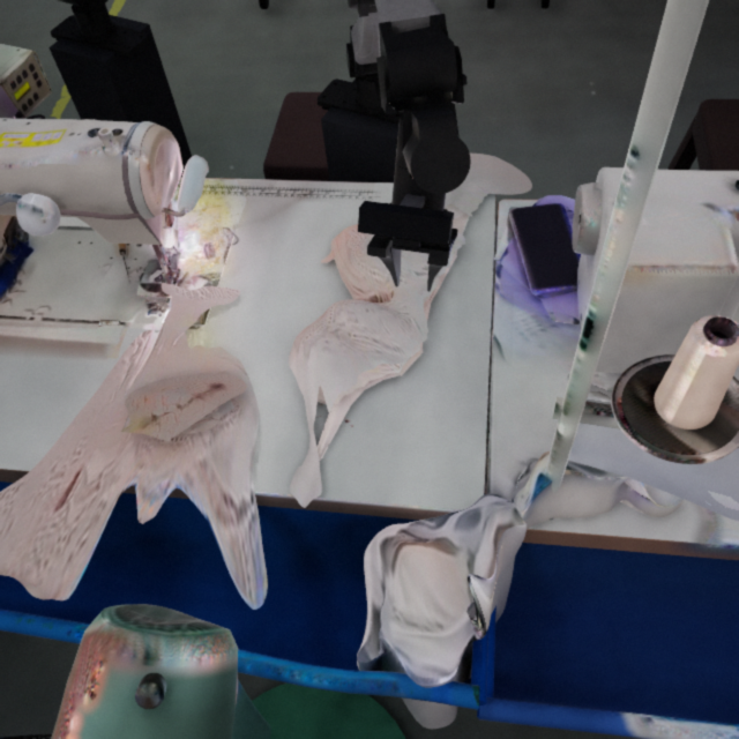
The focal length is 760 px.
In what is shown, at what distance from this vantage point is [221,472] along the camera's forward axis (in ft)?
2.843

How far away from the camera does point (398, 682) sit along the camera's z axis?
2.438ft

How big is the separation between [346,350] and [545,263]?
0.320 metres

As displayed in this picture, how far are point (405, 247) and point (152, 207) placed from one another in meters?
0.324

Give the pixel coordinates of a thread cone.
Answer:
(714, 372)

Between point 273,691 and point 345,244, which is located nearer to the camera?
point 345,244

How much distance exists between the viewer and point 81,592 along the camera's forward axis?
42.71 inches

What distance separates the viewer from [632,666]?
975 millimetres

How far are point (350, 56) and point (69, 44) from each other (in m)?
0.647

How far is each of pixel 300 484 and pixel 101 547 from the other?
0.364 m

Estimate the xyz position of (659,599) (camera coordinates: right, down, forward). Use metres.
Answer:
(0.367, 0.291, 0.956)

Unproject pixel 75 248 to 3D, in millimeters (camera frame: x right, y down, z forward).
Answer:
(-441, -181, 1137)

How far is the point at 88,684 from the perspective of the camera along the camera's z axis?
50.1 centimetres

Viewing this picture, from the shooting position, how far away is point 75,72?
1.491 meters

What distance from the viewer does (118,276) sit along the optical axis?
109.6cm

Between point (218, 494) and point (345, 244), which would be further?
point (345, 244)

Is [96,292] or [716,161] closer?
[96,292]

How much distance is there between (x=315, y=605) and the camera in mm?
1034
